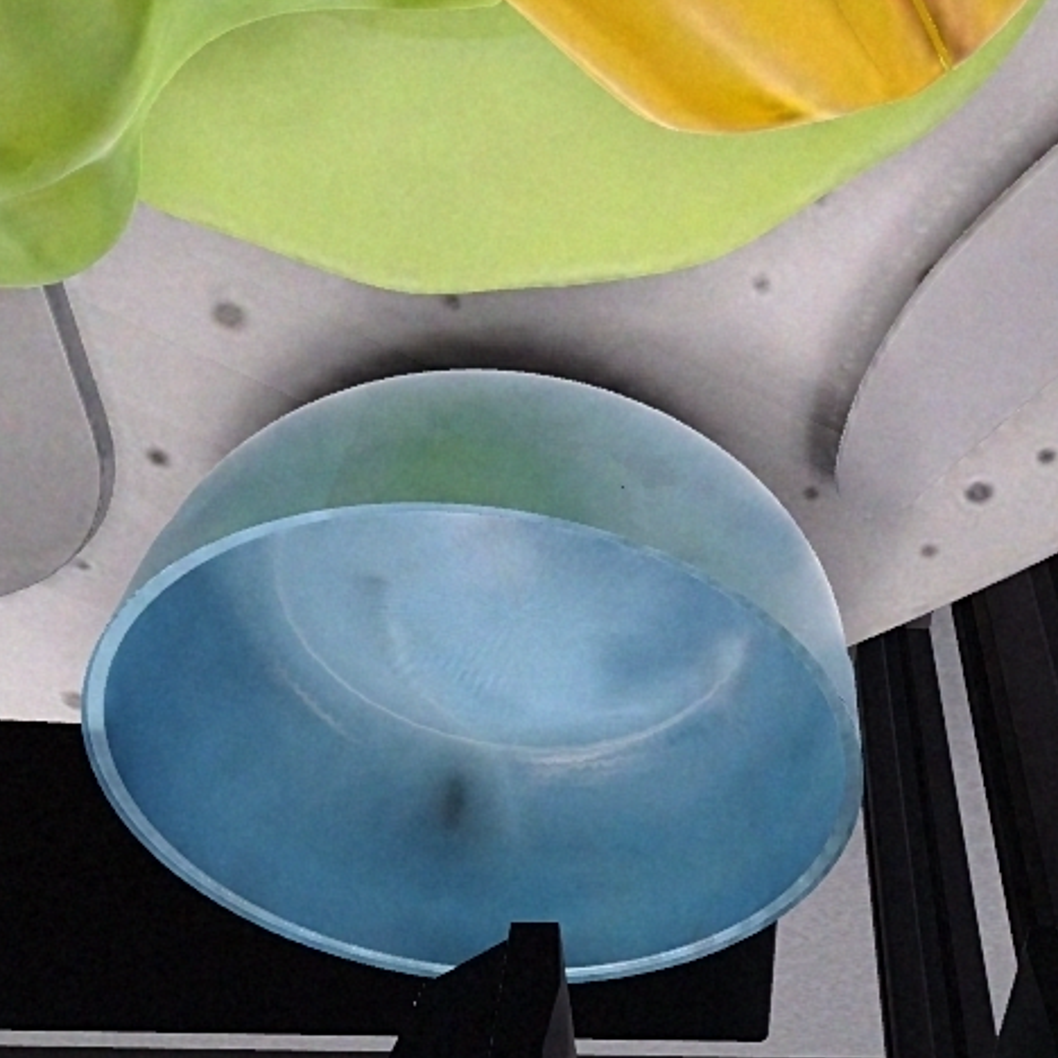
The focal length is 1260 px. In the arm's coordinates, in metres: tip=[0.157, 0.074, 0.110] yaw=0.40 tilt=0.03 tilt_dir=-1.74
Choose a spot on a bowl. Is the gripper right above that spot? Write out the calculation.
Bowl: pixel (566, 606)
Spot straight below the gripper: (778, 662)
Error right in the picture ≈ -0.024 m
Error up in the picture ≈ 0.008 m
Picture right, in the arm's axes = (cos(yaw), sin(yaw)) = (cos(0.40), sin(0.40)) = (0.921, 0.389)
Picture up, in the arm's axes = (-sin(yaw), cos(yaw)) = (-0.389, 0.921)
Move = error right × picture right + error up × picture up = -0.024 × (0.921, 0.389) + 0.008 × (-0.389, 0.921) = (-0.025, -0.002) m
Target = tip + move = (0.157, 0.074) + (-0.025, -0.002) = (0.132, 0.072) m
Distance to move = √((-0.025)² + (-0.002)²) = 0.025 m
Lined up (within 0.02 m)? 0.025 ≥ 0.02, so no
